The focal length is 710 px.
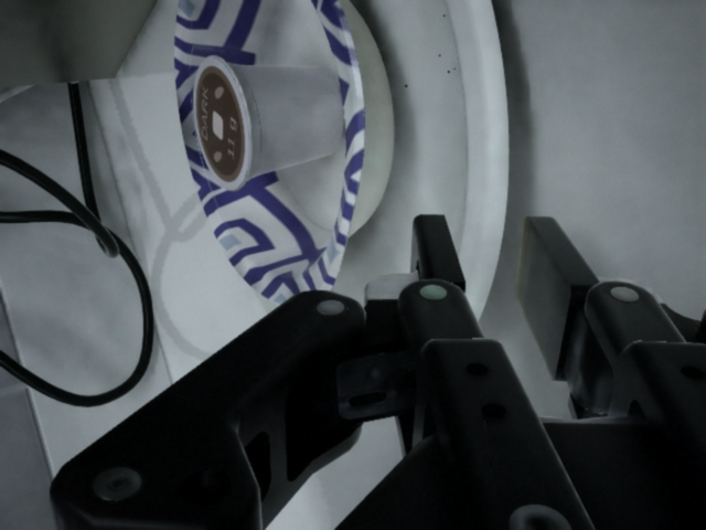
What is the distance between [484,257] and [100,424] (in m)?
0.448

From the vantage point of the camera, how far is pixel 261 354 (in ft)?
0.347

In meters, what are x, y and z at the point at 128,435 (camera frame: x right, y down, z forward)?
(-0.028, 0.021, 0.088)

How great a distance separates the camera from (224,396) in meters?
0.096

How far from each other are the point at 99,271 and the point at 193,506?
534 mm

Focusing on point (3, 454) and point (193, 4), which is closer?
point (193, 4)

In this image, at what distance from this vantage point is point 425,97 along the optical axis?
23.8 cm

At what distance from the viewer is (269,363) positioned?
0.338 feet

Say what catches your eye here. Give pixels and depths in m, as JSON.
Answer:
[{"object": "coffee pod", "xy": [246, 123], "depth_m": 0.247}]

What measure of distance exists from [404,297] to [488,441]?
0.144ft

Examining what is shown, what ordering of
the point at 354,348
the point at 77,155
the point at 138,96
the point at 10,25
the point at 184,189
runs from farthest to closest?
the point at 77,155 → the point at 138,96 → the point at 184,189 → the point at 10,25 → the point at 354,348

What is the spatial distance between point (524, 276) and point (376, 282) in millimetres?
45

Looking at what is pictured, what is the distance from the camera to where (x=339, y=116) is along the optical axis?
27.4 cm

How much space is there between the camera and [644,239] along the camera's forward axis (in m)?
0.182

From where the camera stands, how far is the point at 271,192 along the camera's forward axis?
0.324 metres

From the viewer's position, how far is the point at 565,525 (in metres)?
0.071

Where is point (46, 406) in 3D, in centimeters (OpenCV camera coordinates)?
(-23.4, 10.9, 54.3)

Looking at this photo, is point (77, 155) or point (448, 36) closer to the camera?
point (448, 36)
